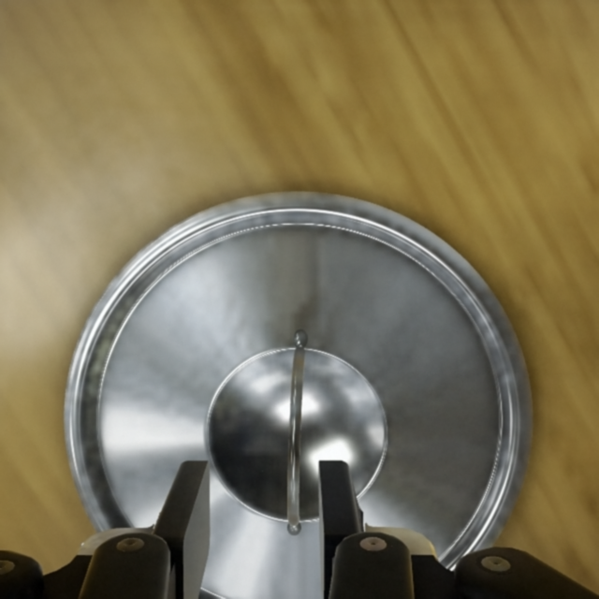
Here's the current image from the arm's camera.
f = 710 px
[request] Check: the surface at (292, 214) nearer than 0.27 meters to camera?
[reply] Yes
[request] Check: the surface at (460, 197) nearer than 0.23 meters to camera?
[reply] Yes
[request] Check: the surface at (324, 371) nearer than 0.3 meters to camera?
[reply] Yes
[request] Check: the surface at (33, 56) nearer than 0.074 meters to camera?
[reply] No
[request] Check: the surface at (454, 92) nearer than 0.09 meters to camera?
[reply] No
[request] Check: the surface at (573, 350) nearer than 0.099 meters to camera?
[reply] No
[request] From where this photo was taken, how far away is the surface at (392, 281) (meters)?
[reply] Depth: 0.180 meters.
